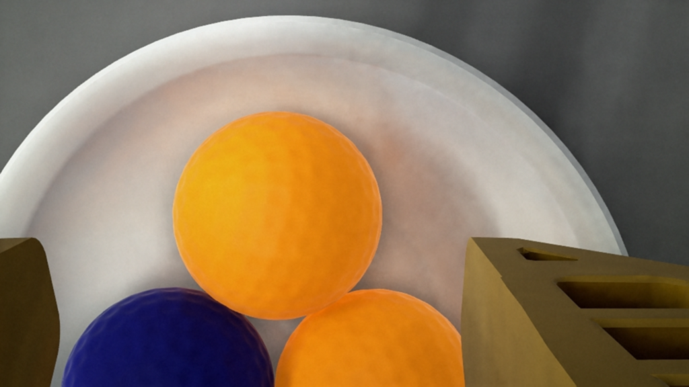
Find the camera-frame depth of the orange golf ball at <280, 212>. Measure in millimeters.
Approx. 131 millimeters.
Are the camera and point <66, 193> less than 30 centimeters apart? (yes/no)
Yes.
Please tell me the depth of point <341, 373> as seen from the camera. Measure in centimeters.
Approx. 13.7 centimeters.
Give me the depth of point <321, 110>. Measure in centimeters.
Approx. 15.7 centimeters.
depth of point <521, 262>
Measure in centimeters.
Approx. 7.2 centimeters.
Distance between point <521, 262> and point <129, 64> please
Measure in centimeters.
Approx. 7.8 centimeters.
